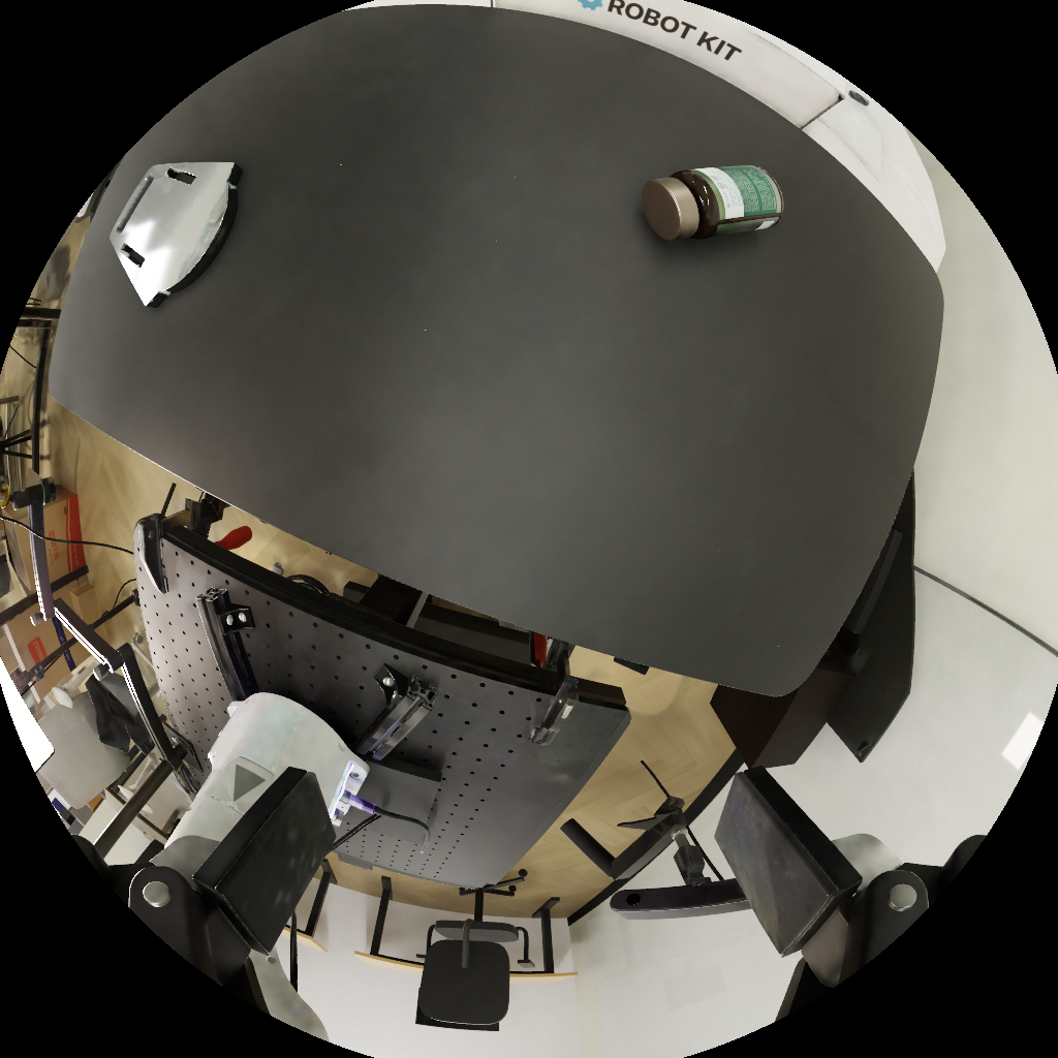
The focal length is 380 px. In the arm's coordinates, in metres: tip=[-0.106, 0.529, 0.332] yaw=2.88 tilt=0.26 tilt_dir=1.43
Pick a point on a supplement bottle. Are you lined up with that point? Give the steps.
Supplement bottle: at (723, 192)
Spot straight below the gripper: (518, 513)
Offset right in the image ≈ 0.153 m
Offset up in the image ≈ 0.271 m
Image right, in the arm's axes = (cos(yaw), sin(yaw)) = (cos(2.88), sin(2.88)) = (-0.966, 0.259)
Image up, in the arm's axes = (-sin(yaw), cos(yaw)) = (-0.259, -0.966)
Move = offset right × image right + offset up × image up = 0.153 × (-0.966, 0.259) + 0.271 × (-0.259, -0.966) = (-0.218, -0.222) m
New position = tip + move = (-0.106, 0.529) + (-0.218, -0.222) = (-0.324, 0.307) m
Length of the move = √((-0.218)² + (-0.222)²) = 0.311 m
Lined up (within 0.02 m)? 0.311 ≥ 0.02, so no
